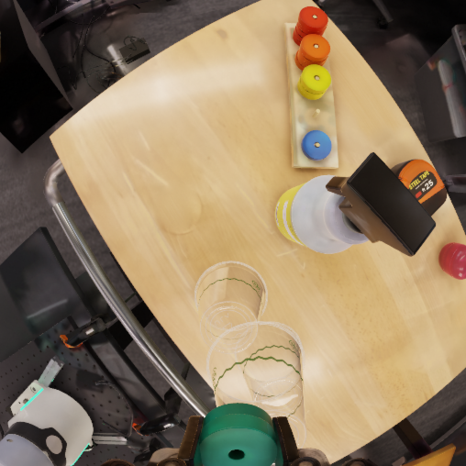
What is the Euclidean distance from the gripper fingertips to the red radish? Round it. Roughly 36 cm.
